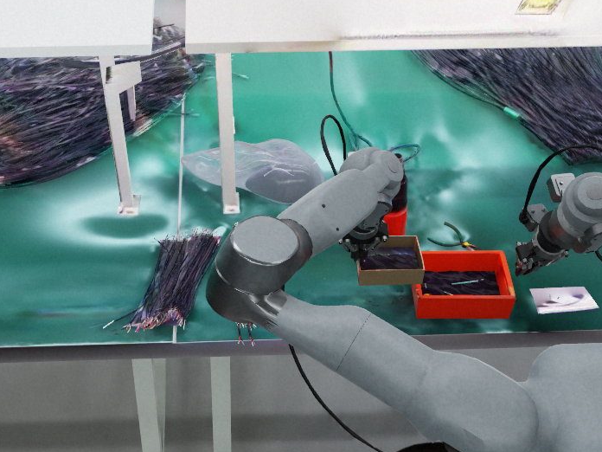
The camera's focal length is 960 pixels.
Distance, point (355, 426) to the white rack at (115, 116)? 1.12 m.
How far does the red tray at (451, 266) lie from the point of view of this shot? 1.90 m.
Report the depth value at point (176, 107). 2.31 m.
Depth-wise, which is further back, point (355, 426) or the white rack at (115, 116)? Point (355, 426).
